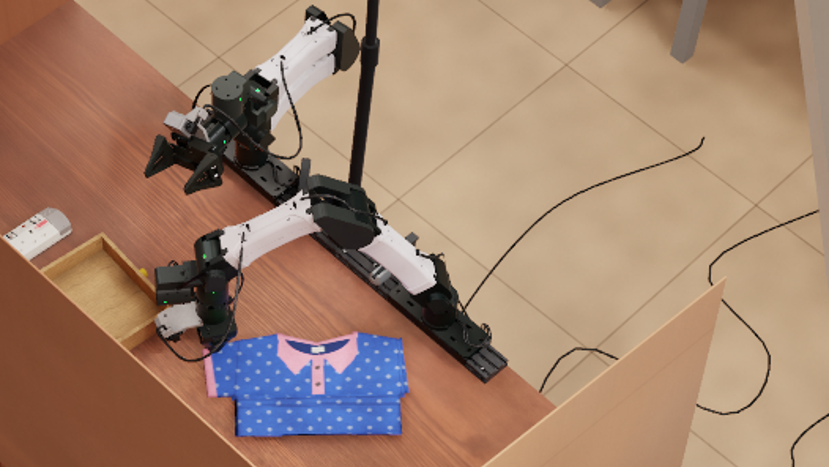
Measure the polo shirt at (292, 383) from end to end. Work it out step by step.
Actual size ≈ 36.2 cm
Edge pixels: (206, 385), (408, 382)
Size in pixels = √((408 - 206)² + (385 - 382)²) = 202 px
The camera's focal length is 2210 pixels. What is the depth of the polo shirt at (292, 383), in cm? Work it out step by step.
Depth = focal length × actual size / size in pixels = 2210 × 36.2 / 202 = 396.0 cm
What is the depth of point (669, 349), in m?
3.307
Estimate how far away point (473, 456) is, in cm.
392.7
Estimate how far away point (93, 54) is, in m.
4.351
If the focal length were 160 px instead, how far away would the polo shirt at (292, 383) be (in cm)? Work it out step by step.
Depth = focal length × actual size / size in pixels = 160 × 36.2 / 202 = 28.7 cm
